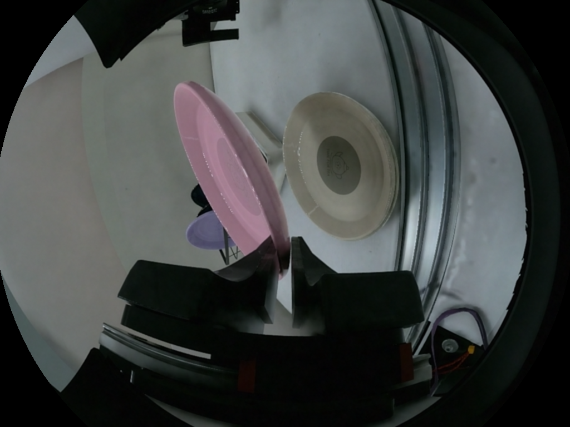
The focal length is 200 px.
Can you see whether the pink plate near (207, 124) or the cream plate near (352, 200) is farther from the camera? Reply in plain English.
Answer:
Between the cream plate near (352, 200) and the pink plate near (207, 124), the one that lies farther from the camera is the cream plate.
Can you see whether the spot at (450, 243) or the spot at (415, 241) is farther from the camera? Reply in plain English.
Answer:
Between the spot at (415, 241) and the spot at (450, 243), the one that lies farther from the camera is the spot at (415, 241).
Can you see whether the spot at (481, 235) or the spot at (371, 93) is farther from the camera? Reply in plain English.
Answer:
Between the spot at (371, 93) and the spot at (481, 235), the one that lies farther from the camera is the spot at (371, 93).
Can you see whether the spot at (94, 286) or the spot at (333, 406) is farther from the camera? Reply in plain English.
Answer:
Between the spot at (333, 406) and the spot at (94, 286), the one that lies farther from the camera is the spot at (94, 286).
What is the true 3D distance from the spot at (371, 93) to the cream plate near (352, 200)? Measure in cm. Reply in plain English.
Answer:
Going straight from the spot at (371, 93) to the cream plate near (352, 200) covers 14.5 cm.
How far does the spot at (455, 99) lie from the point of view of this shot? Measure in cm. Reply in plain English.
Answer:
The estimated depth of the spot at (455, 99) from the camera is 12.3 cm.
